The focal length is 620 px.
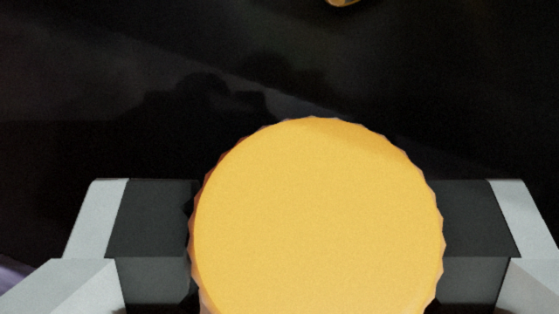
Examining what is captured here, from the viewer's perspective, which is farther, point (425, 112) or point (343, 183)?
point (425, 112)

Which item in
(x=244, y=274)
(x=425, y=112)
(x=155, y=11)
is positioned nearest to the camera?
(x=244, y=274)

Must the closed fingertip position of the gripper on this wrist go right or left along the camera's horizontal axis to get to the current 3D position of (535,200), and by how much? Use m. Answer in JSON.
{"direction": "right", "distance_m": 0.129}

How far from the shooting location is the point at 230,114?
0.337 m

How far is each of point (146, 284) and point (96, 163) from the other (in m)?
0.264

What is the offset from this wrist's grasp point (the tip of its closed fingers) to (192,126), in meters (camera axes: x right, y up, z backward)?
(-0.051, 0.024, -0.241)

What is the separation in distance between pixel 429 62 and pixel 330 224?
0.297 meters

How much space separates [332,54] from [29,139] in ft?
0.566

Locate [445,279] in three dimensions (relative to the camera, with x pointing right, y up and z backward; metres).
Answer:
(0.020, -0.015, -0.076)

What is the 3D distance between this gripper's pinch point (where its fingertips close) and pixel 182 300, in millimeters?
24

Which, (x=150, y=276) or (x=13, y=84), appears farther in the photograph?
(x=13, y=84)

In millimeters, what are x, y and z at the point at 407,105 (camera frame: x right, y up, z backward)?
(70, 28, -339)

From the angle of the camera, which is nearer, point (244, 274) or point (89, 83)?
point (244, 274)

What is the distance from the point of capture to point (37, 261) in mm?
309

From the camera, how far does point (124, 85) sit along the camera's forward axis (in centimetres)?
34.3

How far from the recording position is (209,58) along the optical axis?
349 mm

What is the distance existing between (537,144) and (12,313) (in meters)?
0.315

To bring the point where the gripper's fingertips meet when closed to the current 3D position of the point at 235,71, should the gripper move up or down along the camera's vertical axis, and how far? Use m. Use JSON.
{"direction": "up", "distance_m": 0.055}

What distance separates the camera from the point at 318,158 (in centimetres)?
7.2

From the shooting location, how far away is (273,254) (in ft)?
0.225

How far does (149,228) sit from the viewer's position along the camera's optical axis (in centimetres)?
7.7

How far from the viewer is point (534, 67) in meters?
0.348

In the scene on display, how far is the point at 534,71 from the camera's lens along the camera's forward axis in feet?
1.139

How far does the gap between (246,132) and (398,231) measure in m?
0.267

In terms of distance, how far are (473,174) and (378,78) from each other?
0.243ft

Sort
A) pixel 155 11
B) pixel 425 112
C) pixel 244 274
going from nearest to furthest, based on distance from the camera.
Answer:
pixel 244 274 < pixel 425 112 < pixel 155 11

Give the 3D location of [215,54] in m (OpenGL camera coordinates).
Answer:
(-0.036, 0.058, -0.350)
